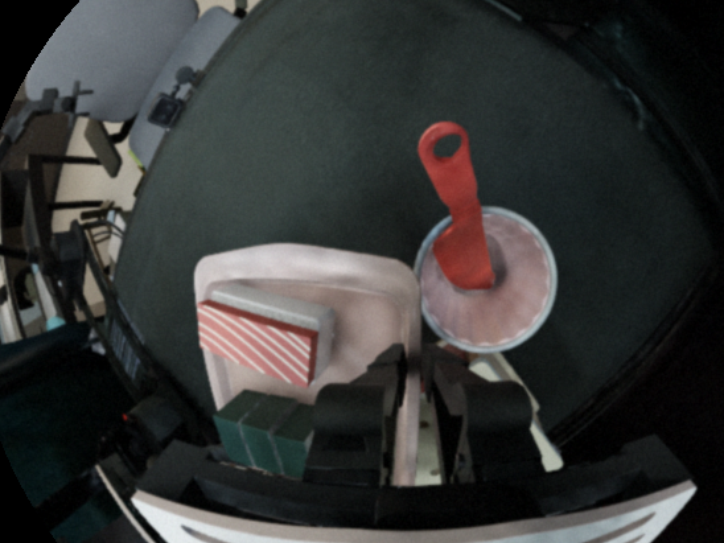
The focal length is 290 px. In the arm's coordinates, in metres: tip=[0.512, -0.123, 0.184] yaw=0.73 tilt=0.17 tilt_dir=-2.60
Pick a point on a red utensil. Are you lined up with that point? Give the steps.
Red utensil: at (451, 247)
Spot straight below the gripper: (433, 289)
Error right in the picture: about 0.017 m
Error up in the picture: about 0.052 m
Picture right, in the arm's axes = (cos(yaw), sin(yaw)) = (cos(0.73), sin(0.73)) = (0.745, 0.667)
Picture up, in the arm's axes = (-sin(yaw), cos(yaw)) = (-0.667, 0.745)
Move = error right * picture right + error up * picture up = 0.017 * (0.745, 0.667) + 0.052 * (-0.667, 0.745) = (-0.022, 0.050) m
Goal = tip + move = (0.512, -0.123) + (-0.022, 0.050) = (0.490, -0.073) m
Length of the move = sqrt((-0.022)^2 + 0.050^2) = 0.055 m
Lined up (within 0.02 m)? 0.055 >= 0.02, so no
